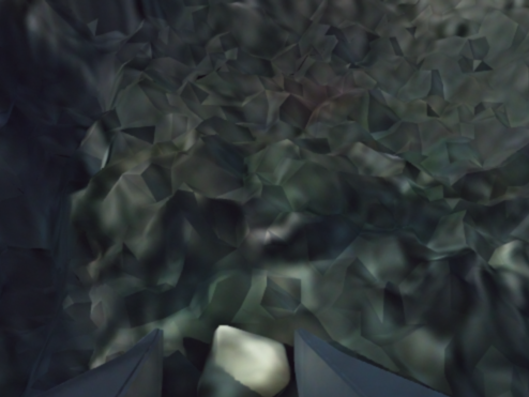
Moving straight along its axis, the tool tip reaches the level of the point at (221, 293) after 1.3 cm.
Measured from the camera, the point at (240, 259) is 17.4 cm away.
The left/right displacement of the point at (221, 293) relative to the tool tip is 0.2 cm to the left.
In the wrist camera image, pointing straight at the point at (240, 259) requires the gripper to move up.
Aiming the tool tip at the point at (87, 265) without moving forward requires 5.0 cm to the left and 2.2 cm up.
